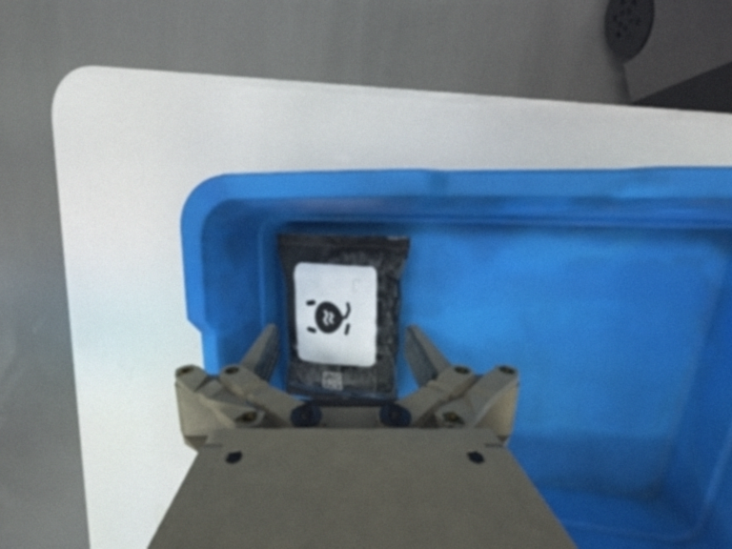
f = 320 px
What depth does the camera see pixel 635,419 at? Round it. approx. 24 cm
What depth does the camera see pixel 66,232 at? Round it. approx. 24 cm
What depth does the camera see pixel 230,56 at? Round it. approx. 88 cm
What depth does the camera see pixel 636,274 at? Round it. approx. 21 cm
